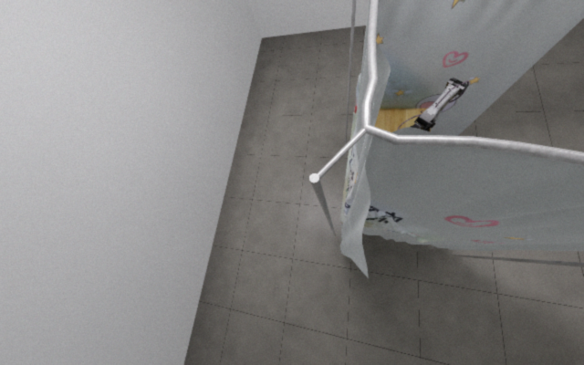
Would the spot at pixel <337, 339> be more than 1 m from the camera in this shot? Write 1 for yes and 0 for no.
1

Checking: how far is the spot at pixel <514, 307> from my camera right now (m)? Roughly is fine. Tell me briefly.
It's about 1.7 m away.

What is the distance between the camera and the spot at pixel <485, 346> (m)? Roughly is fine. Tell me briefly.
Somewhere near 1.6 m.

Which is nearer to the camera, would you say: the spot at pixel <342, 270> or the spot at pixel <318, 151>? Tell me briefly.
The spot at pixel <342, 270> sits closer.

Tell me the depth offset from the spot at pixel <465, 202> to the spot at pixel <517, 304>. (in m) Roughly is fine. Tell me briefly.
Estimated 1.1 m.

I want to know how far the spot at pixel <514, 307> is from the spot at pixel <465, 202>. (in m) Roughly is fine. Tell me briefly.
2.0 m

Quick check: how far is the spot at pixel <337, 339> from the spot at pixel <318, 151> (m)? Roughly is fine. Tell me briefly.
Roughly 1.9 m in a straight line.

